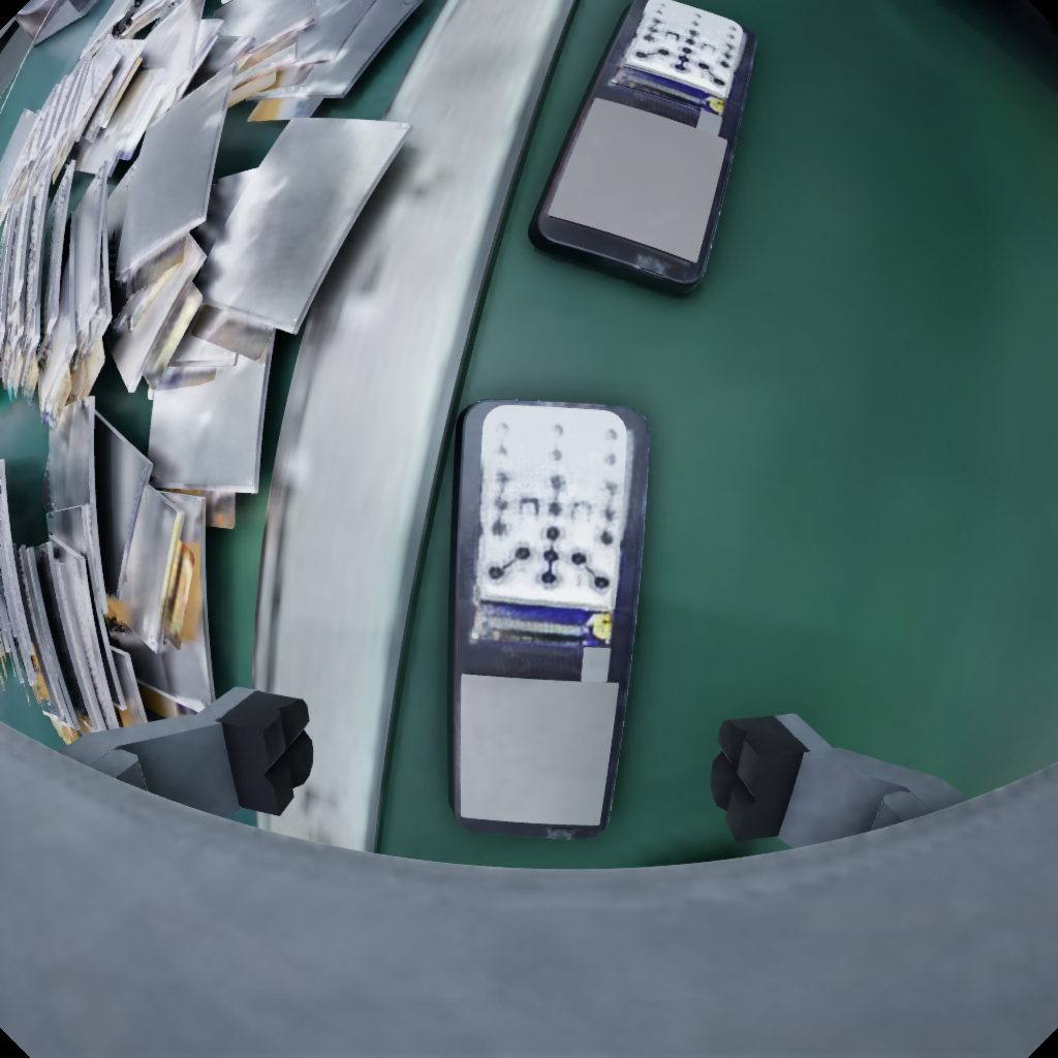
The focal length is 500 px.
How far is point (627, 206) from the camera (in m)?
0.116
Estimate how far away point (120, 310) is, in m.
0.116
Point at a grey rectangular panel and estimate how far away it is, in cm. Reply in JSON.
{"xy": [173, 182], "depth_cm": 10.3}
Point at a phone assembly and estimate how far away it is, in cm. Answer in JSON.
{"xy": [522, 527], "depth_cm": 12.6}
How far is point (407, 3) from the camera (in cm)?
10.5
